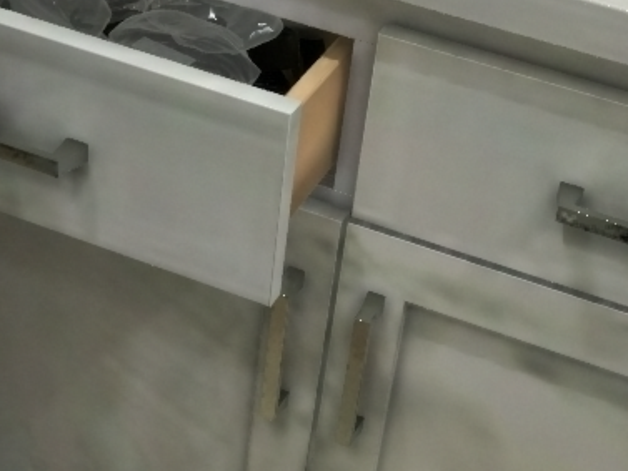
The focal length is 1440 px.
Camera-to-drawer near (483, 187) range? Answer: about 1063 mm
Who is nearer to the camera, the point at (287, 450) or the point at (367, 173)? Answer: the point at (367, 173)
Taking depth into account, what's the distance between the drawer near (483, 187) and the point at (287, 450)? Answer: about 352 mm
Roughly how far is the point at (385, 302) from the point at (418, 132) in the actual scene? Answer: about 161 mm
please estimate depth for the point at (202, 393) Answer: about 1305 mm
